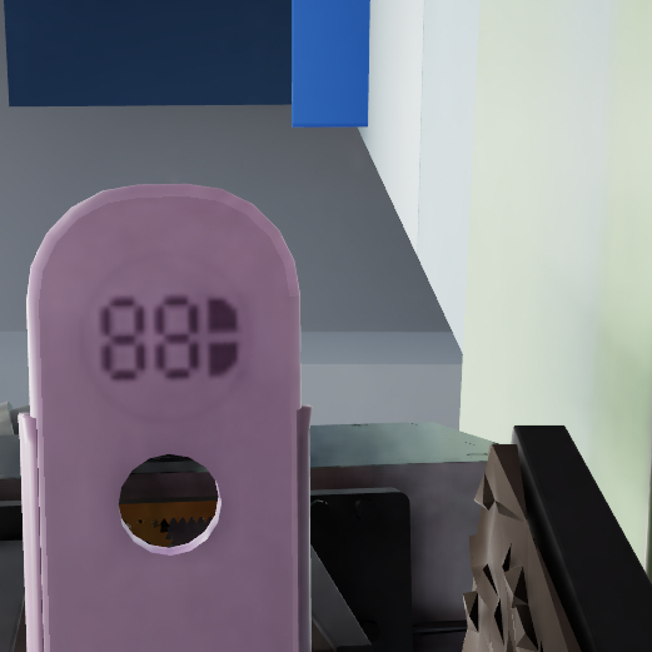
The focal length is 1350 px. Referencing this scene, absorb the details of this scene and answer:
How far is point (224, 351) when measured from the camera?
13.7 centimetres

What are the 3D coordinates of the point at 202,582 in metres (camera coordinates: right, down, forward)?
(-0.013, 0.027, 0.139)

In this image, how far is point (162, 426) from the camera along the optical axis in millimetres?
136

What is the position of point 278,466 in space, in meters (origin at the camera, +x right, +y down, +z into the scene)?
(-0.005, 0.015, 0.139)

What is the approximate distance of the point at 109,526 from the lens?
0.448ft

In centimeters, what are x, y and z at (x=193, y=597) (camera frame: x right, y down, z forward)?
(-1.4, 2.8, 13.9)

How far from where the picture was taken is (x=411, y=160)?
143.0 centimetres

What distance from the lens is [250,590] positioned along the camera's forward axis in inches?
5.51

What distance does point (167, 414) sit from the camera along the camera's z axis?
136mm

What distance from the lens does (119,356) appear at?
0.442 ft

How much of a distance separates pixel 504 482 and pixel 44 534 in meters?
0.055

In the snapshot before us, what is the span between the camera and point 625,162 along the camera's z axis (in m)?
0.450

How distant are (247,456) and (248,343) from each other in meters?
0.012

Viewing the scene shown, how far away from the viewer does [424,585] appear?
0.244 m
